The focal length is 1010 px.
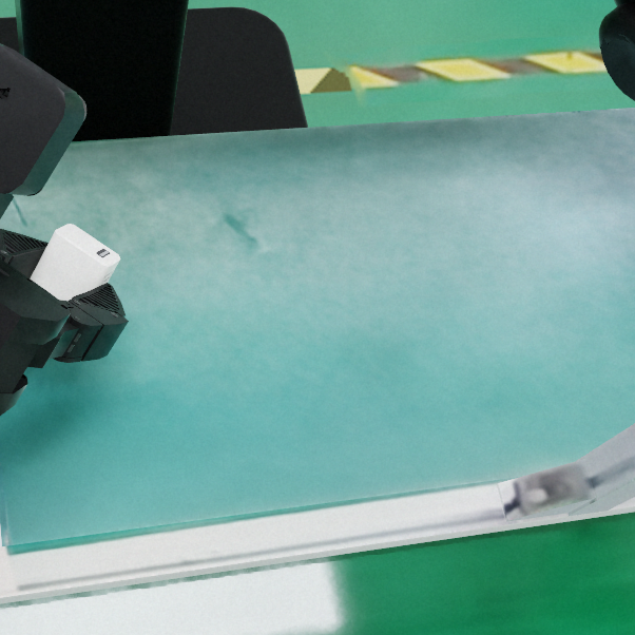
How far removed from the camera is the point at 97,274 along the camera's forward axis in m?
0.586

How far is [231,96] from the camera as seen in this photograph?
132.3 centimetres

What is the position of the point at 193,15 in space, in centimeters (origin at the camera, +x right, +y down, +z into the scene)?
(-16.8, -40.7, 136.5)

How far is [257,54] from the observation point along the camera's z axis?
4.463ft

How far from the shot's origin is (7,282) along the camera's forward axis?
1.485 ft

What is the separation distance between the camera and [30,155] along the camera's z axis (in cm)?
38.0

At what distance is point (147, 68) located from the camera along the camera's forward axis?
970 millimetres

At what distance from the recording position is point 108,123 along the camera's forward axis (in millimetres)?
1038

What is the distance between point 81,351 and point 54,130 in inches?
7.06

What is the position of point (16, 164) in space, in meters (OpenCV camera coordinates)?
(-0.115, -0.059, 0.381)

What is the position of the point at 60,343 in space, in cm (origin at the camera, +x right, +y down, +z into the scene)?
(-13.1, 1.3, 50.4)

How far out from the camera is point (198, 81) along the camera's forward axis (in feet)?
4.337

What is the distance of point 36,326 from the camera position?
0.436 metres
